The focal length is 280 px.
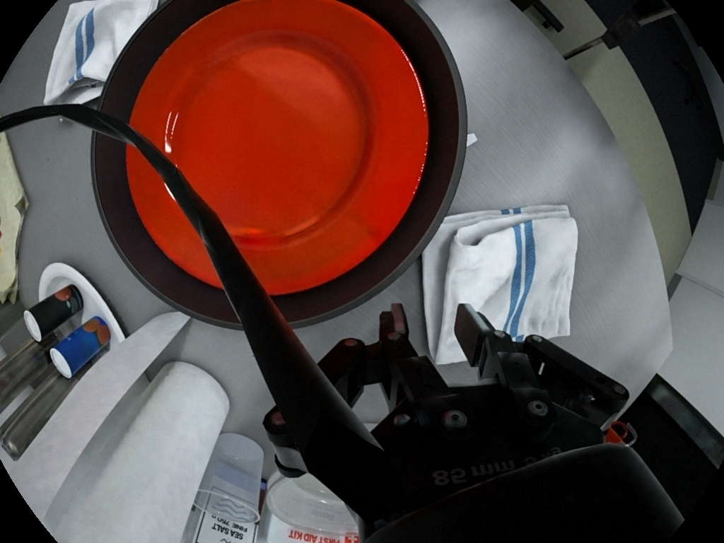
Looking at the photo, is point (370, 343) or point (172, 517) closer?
point (172, 517)

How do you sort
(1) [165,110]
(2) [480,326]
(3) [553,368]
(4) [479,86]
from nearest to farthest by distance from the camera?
(3) [553,368] < (2) [480,326] < (1) [165,110] < (4) [479,86]

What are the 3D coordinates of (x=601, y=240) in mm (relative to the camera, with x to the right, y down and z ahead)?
(303, -40, 264)

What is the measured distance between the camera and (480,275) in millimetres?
220

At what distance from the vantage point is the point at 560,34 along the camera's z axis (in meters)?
0.86

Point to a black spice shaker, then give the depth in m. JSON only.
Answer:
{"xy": [51, 311], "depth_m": 0.185}

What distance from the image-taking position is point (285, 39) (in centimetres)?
16.3

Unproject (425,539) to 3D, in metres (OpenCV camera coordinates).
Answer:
(0.010, 0.042, 0.029)

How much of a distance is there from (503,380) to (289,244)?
179 millimetres

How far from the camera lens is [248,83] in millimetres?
178

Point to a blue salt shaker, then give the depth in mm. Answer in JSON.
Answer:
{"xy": [74, 353], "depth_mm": 192}

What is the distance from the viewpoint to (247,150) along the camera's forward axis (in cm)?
19.7

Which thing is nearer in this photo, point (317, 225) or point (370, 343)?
point (317, 225)

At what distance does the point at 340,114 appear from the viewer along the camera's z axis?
19.3cm

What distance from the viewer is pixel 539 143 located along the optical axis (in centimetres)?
22.5

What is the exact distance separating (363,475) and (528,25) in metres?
0.37

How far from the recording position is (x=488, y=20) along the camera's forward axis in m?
0.18

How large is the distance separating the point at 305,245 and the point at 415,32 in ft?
0.62

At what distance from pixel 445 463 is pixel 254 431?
36.0 cm
